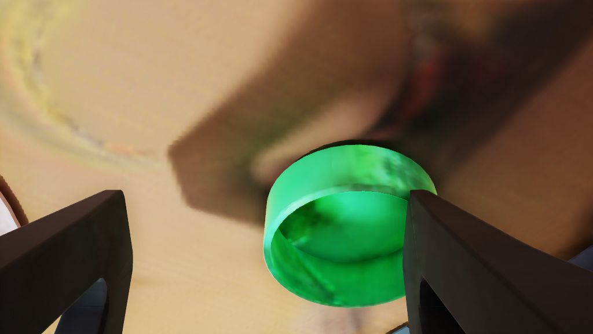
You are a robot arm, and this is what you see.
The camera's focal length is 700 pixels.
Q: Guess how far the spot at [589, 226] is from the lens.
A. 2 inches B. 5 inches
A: B
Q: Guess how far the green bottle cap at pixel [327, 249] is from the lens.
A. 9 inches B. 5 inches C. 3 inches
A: B
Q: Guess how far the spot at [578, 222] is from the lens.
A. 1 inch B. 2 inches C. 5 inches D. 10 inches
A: C
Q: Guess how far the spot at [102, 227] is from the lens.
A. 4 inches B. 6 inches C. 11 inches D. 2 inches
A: A
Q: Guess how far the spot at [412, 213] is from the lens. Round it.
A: 4 inches
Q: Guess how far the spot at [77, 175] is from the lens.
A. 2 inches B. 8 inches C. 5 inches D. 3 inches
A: C
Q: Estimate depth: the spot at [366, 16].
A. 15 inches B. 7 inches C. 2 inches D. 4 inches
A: D
